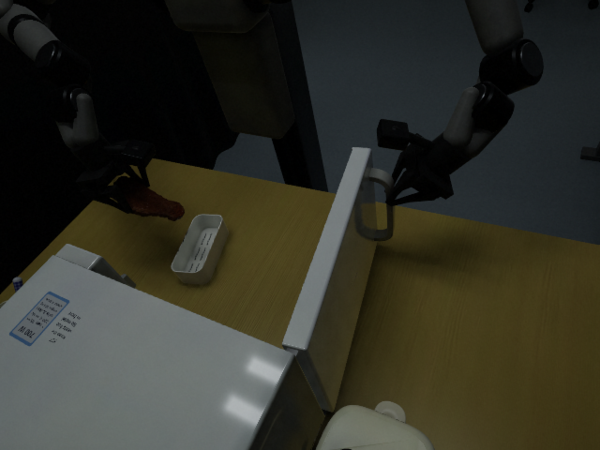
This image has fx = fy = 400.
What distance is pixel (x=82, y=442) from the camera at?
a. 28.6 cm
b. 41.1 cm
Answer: b
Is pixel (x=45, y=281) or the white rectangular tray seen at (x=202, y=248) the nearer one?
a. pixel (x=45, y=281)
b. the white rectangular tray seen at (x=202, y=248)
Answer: a
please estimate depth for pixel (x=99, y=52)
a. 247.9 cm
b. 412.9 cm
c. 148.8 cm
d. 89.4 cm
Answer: c
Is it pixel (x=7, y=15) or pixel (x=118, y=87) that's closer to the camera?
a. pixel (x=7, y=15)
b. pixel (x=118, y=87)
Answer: a
